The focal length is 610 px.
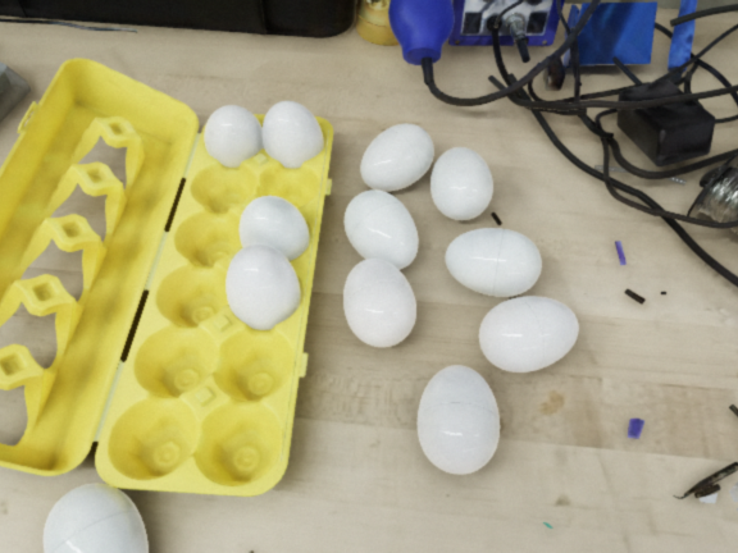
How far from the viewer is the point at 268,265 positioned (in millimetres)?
354

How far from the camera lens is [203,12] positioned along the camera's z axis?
1.932 ft

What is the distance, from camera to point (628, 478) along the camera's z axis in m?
0.35

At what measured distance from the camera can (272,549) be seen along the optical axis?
1.054 feet

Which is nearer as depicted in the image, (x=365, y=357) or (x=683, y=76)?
(x=365, y=357)

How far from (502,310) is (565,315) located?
37 mm

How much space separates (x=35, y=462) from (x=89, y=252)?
0.13 meters

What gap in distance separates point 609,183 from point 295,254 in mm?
235

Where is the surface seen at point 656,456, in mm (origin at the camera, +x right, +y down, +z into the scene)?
(165, 103, 353)

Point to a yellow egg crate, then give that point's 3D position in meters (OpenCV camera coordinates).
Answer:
(163, 414), at (-0.118, 0.079, 0.349)

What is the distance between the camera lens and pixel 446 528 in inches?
12.94

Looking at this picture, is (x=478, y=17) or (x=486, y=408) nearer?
(x=486, y=408)

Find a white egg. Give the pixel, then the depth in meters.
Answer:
(249,274), 0.352 meters

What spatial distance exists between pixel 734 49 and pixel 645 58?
120mm

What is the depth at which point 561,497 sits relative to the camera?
33.9 centimetres

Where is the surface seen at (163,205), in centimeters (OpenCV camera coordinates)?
(-14.6, -5.0, 43.1)

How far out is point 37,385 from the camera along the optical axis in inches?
13.07

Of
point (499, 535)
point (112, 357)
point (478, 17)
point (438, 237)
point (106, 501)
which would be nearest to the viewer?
point (106, 501)

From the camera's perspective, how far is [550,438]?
0.36 meters
